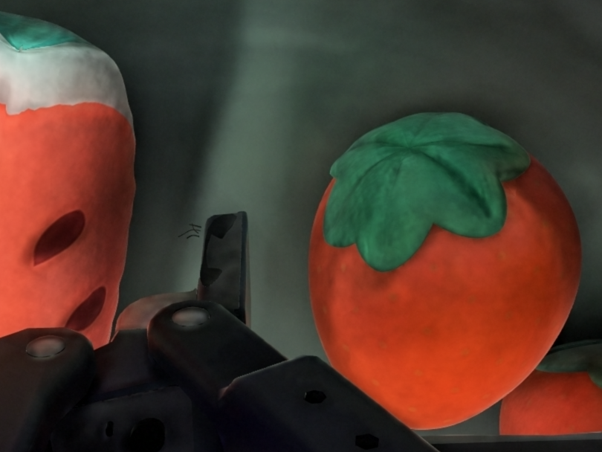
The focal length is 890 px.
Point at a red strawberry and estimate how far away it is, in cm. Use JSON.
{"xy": [421, 280], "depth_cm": 14.2}
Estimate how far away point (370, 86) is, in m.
0.180
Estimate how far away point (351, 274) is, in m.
0.151
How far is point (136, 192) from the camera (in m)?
0.189
